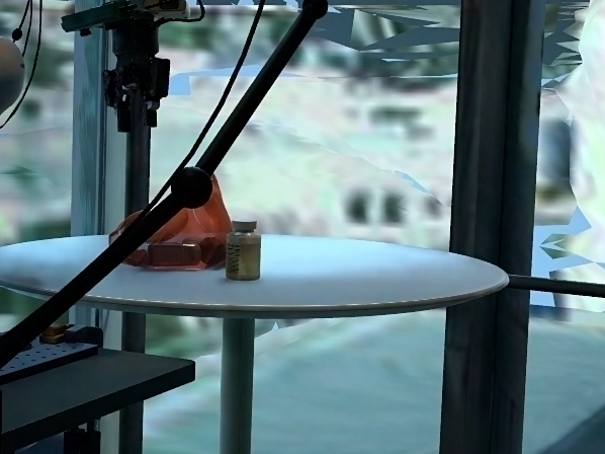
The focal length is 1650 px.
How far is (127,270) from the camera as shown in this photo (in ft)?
8.856

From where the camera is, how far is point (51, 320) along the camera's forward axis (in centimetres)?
181.7

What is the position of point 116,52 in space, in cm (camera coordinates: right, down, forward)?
(-29.1, -27.4, 258.3)

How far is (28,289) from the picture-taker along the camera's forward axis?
8.155 feet

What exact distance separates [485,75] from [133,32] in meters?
1.301

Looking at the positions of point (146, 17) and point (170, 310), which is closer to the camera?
point (170, 310)

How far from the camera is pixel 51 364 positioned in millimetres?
2176

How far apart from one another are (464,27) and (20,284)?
150.0cm

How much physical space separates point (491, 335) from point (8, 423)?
7.033ft

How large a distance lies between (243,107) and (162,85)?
24.27 inches

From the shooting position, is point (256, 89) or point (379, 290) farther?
point (379, 290)

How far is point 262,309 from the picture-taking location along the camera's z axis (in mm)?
2371

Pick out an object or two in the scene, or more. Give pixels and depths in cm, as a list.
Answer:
- pill bottle [241,249]: 260.5 cm

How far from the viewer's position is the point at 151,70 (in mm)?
2547

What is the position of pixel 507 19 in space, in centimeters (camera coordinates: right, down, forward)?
(47.0, -47.4, 378.2)

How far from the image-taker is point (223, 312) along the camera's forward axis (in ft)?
7.810

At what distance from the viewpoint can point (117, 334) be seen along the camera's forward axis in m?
4.108
